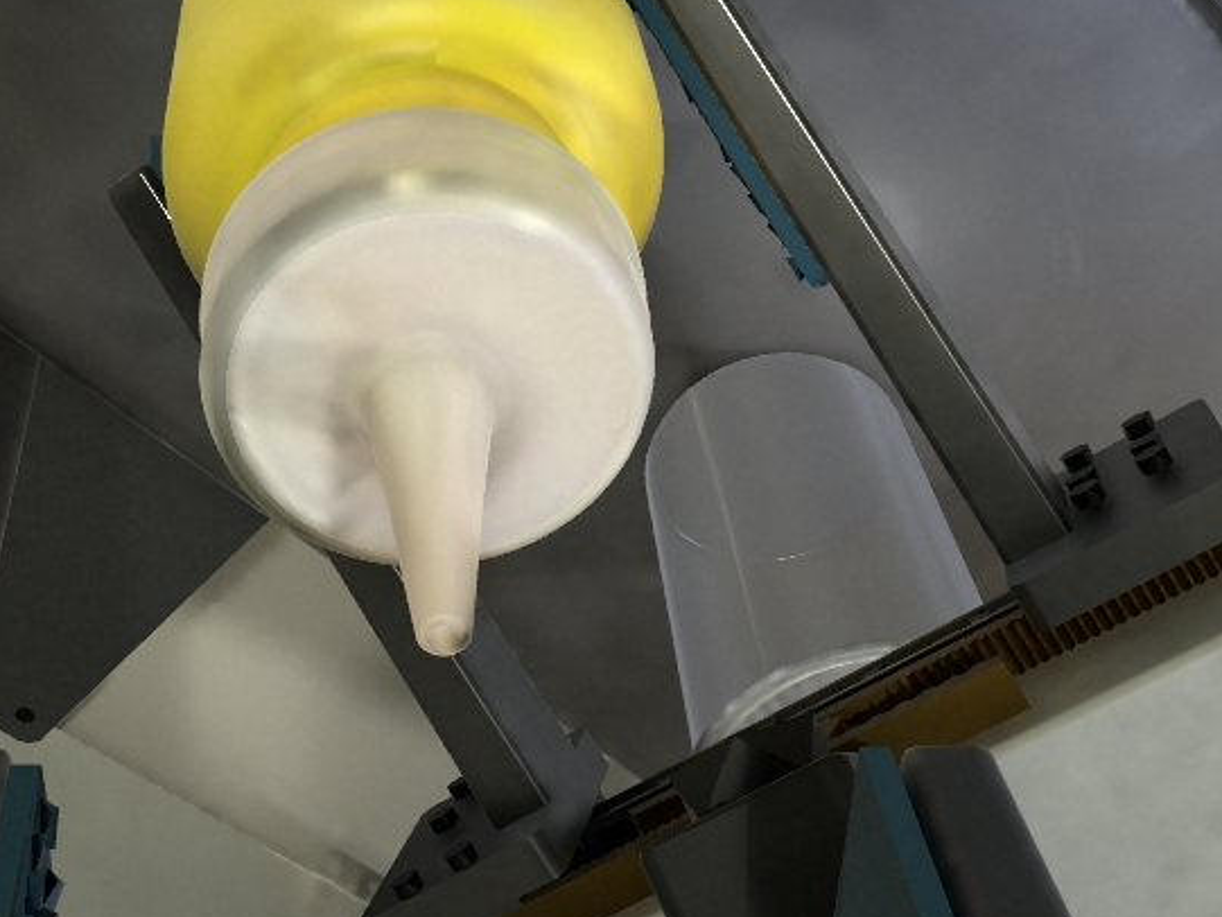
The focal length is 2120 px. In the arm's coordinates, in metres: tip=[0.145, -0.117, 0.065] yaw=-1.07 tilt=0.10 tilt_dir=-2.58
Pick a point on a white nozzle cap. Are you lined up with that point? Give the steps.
White nozzle cap: pixel (407, 330)
Where the gripper would land: (438, 646)
Error right in the image ≈ -0.001 m
Error up in the image ≈ 0.009 m
Image right, in the arm's axes = (cos(yaw), sin(yaw)) = (cos(-1.07), sin(-1.07)) = (0.480, -0.877)
Image up, in the arm's axes = (-sin(yaw), cos(yaw)) = (0.877, 0.480)
Move = error right × image right + error up × image up = -0.001 × (0.480, -0.877) + 0.009 × (0.877, 0.480) = (0.007, 0.005) m
New position = tip + move = (0.145, -0.117) + (0.007, 0.005) = (0.152, -0.112) m
Length of the move = √(0.007² + 0.005²) = 0.009 m
Lined up (within 0.02 m)? 0.009 < 0.02, so yes
